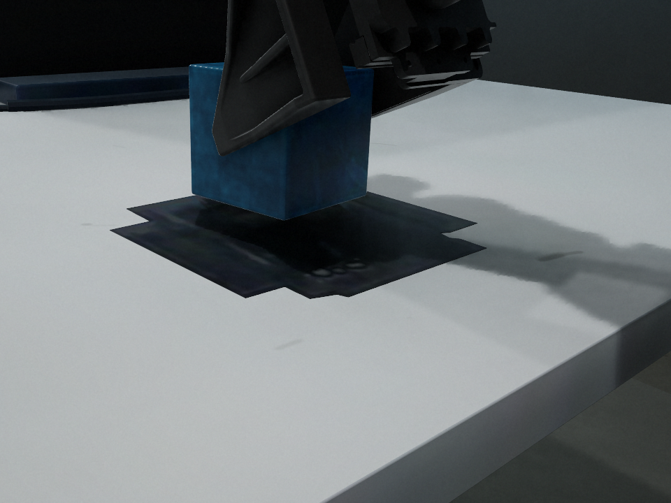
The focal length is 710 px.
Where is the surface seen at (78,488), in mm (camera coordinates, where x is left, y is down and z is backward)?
(58, 54, -158)

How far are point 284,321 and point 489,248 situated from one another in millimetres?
119

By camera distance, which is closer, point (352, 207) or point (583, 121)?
point (352, 207)

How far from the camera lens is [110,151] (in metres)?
0.476

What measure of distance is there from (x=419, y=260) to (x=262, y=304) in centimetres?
7.9

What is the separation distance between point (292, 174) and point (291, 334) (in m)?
0.080

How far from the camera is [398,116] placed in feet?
2.125

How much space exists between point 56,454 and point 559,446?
1444mm

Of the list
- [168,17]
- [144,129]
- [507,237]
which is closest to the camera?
[507,237]

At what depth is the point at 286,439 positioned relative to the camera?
17.9 cm

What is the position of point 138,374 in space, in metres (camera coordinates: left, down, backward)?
(0.058, 0.036, -0.205)

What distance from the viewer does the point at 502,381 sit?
0.211 meters

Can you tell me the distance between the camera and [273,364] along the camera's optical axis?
214 millimetres

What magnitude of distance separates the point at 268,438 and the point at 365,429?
2.5cm

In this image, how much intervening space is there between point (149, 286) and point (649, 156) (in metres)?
0.396

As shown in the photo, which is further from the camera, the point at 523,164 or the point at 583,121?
the point at 583,121

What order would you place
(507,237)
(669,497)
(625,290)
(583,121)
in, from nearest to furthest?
1. (625,290)
2. (507,237)
3. (583,121)
4. (669,497)

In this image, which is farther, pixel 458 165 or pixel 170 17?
pixel 170 17

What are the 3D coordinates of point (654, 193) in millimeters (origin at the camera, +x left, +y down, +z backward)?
(-185, -33, -420)

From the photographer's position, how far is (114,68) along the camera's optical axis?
72.6 centimetres

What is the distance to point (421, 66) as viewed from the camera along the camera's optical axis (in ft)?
0.828

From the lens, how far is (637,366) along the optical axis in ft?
0.888

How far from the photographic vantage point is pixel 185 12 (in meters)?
0.764
